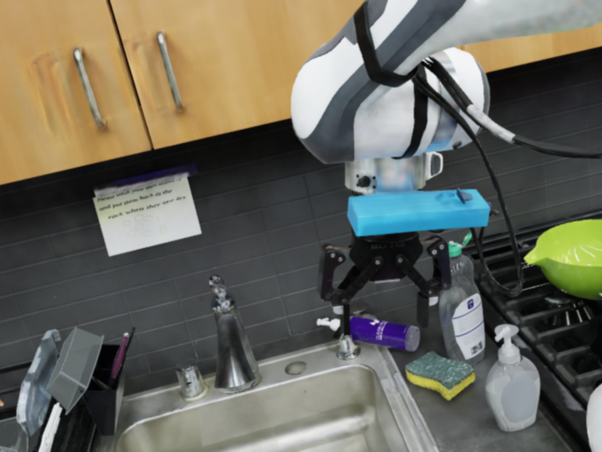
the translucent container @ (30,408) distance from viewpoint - 1.1 metres
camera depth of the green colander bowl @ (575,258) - 1.2 metres
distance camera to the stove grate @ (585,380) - 0.9 metres
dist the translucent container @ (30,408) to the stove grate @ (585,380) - 0.9 metres
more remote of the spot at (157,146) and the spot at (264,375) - the spot at (264,375)
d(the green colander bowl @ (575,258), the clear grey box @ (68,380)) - 0.9 metres
